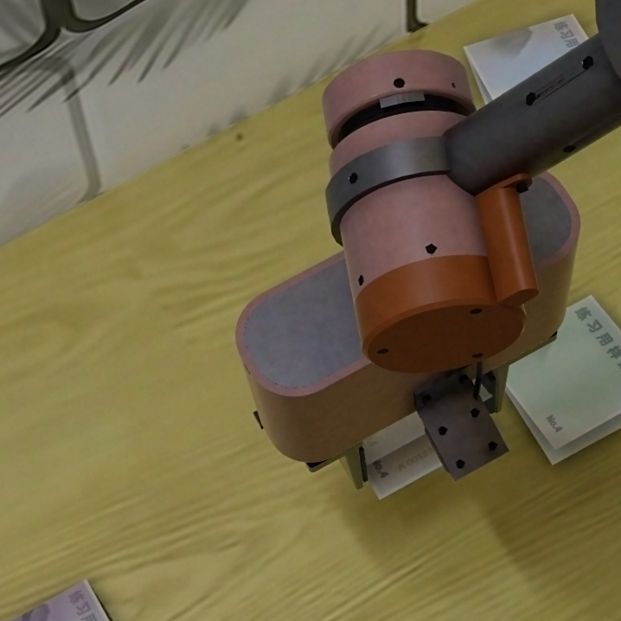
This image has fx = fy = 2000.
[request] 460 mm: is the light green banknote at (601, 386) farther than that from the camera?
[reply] yep
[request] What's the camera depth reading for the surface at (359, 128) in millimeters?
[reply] about 657 mm
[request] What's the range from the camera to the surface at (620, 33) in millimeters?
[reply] about 578 mm
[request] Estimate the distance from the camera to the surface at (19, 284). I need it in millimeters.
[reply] about 1095 mm
